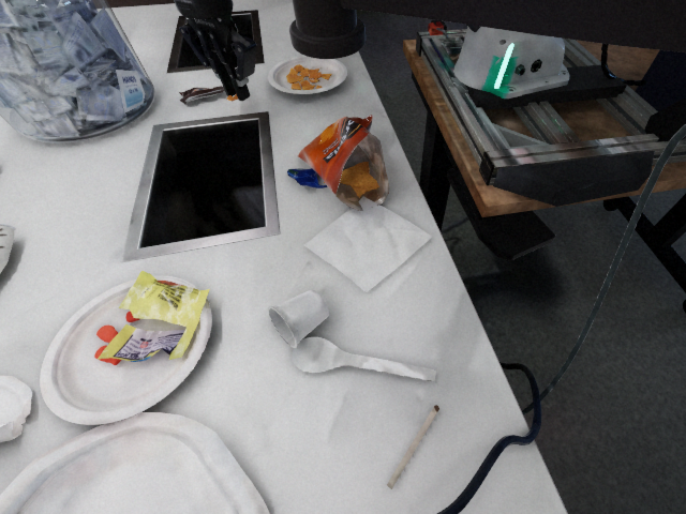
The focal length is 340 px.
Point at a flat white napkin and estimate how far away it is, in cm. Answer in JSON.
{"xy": [369, 247], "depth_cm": 42.8}
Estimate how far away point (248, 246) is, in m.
0.432
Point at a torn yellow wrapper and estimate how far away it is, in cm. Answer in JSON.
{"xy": [176, 307], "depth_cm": 35.8}
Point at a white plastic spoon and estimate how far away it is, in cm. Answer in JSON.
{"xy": [313, 354], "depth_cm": 35.0}
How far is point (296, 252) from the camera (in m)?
0.429
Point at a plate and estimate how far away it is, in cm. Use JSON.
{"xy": [274, 76], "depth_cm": 65.6}
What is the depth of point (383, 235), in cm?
43.8
